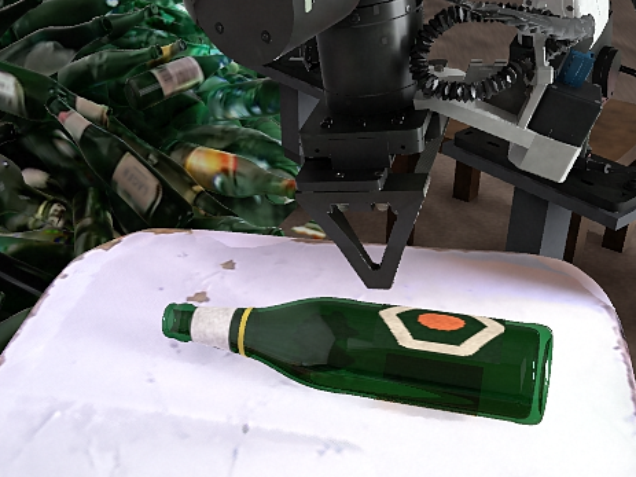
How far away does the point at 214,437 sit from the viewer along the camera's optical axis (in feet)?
1.736

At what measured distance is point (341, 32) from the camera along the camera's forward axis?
0.414 m

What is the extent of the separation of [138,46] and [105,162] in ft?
1.028

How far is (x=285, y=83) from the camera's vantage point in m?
1.066

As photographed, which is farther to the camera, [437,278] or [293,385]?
[437,278]

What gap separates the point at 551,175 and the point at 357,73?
11.5cm

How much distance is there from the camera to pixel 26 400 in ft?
1.833

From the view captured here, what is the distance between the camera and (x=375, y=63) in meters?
0.418

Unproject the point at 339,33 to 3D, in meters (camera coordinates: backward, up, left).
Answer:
(-0.415, 0.103, -0.011)

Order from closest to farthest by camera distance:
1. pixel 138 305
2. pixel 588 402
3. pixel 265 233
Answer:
pixel 588 402 → pixel 138 305 → pixel 265 233

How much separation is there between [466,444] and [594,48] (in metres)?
0.373

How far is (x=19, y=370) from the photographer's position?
58.7 centimetres

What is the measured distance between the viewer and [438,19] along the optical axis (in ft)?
1.341

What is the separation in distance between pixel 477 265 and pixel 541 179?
144 mm

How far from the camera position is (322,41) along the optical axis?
1.404 feet

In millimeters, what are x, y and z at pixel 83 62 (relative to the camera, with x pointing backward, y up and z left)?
(-1218, 270, 360)

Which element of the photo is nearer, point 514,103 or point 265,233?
point 514,103
